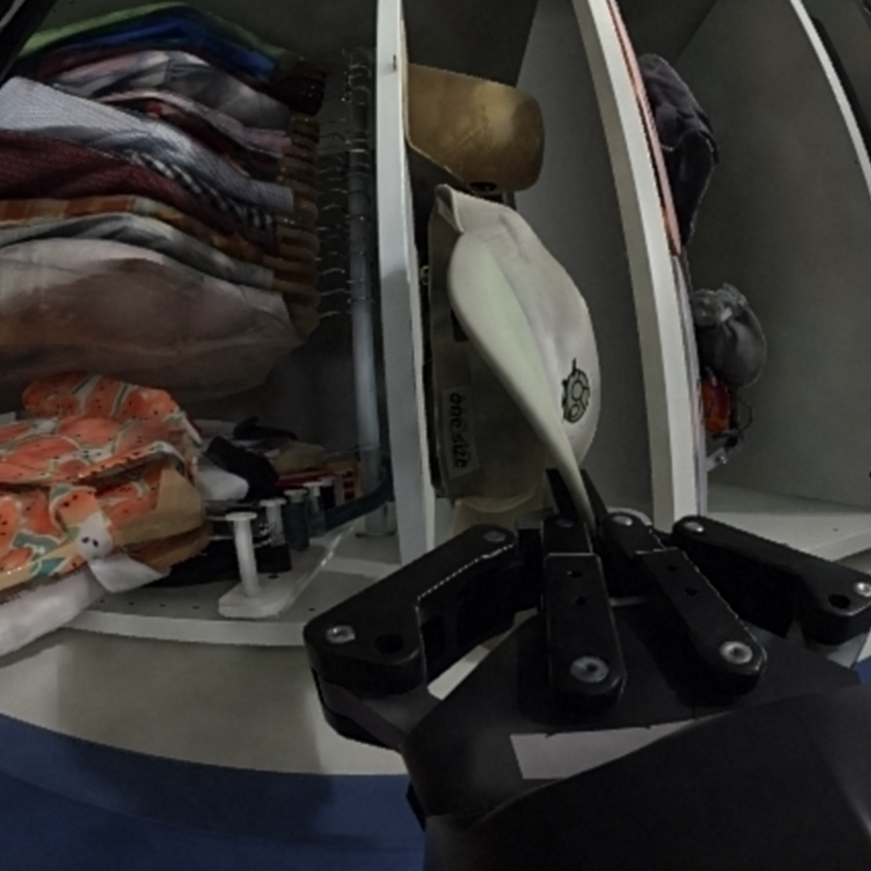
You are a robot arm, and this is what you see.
For alignment with the white shirt at pixel (37, 613), is a left correction of the hand required?
A) No
B) Yes
B
Approach-axis distance from fingertips to the white shirt at pixel (37, 613), please.
A) 6.3 centimetres
B) 4.0 centimetres
C) 9.9 centimetres
B
Up-down offset from the TCP line to the white shirt at pixel (37, 613), per the wrist camera?
A) 13.4 centimetres up
B) 13.4 centimetres down
B
